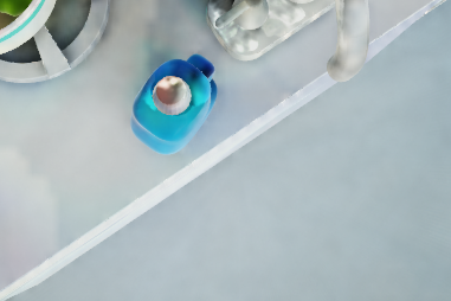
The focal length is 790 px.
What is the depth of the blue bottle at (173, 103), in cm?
55.9
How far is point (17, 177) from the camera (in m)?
0.599
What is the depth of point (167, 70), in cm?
51.7
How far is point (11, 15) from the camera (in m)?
0.591
